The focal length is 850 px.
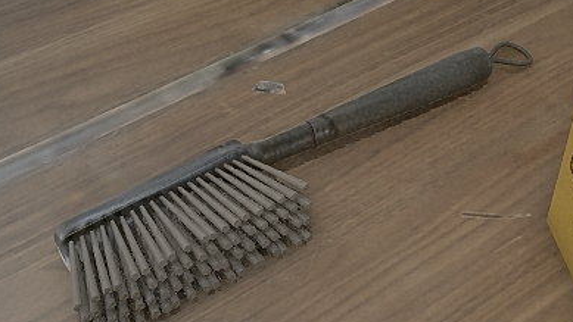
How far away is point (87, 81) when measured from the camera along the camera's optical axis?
565 millimetres

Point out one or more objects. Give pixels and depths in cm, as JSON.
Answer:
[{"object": "gray brush", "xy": [217, 199], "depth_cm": 46.7}]

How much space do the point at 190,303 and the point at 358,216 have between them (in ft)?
0.34

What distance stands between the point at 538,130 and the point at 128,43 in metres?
0.28

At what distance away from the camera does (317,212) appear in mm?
478

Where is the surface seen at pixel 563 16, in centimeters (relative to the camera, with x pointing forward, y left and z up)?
(58.8, -19.5, 10.2)

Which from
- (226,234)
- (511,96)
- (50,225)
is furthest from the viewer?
(511,96)

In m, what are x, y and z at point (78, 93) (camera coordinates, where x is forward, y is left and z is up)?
(0.557, 0.133, 0.044)

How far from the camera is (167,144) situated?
1.708 feet

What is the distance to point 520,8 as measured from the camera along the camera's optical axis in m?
0.60

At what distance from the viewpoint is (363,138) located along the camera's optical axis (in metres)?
0.52

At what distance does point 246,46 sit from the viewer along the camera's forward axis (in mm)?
582

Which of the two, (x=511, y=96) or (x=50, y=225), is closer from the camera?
(x=50, y=225)

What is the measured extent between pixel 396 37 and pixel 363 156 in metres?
0.12

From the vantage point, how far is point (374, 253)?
0.46 metres

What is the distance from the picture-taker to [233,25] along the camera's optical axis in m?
0.60

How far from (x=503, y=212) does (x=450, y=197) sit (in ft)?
0.10
